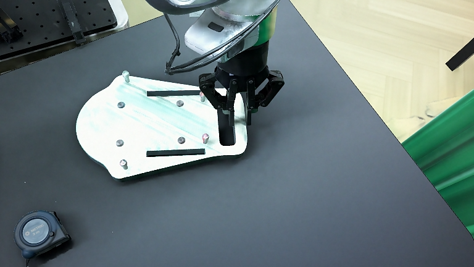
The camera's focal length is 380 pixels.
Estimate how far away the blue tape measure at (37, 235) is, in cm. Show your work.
Physical size ~ 6.0 cm
Opposite edges: (25, 215), (47, 250)
Size in the image = sqrt((47 - 25)**2 + (250 - 215)**2) = 41 px
Depth = focal length * physical size / size in the image = 380 * 6.0 / 41 = 55.6 cm
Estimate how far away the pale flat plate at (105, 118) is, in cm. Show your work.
Physical size ~ 28.2 cm
Opposite edges: (77, 136), (243, 101)
Size in the image = sqrt((243 - 77)**2 + (136 - 101)**2) = 170 px
Depth = focal length * physical size / size in the image = 380 * 28.2 / 170 = 63.0 cm
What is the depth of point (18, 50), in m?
0.68
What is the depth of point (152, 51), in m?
0.72
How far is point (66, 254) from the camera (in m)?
0.56
